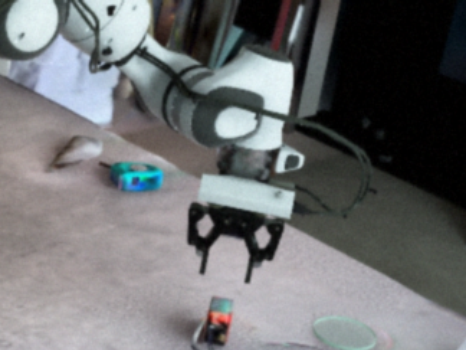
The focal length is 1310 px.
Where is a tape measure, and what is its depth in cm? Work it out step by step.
Position in the image: (216, 316)
Opposite edges: (199, 319), (228, 331)
Apparent size = √((228 - 199)² + (331 - 319)²) = 31 px
Physical size ≈ 4.9 cm
Depth = focal length · physical size / apparent size = 1310 · 4.9 / 31 = 207.1 cm
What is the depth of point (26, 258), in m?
2.178
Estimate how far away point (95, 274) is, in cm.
216.1
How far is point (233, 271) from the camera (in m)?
2.239
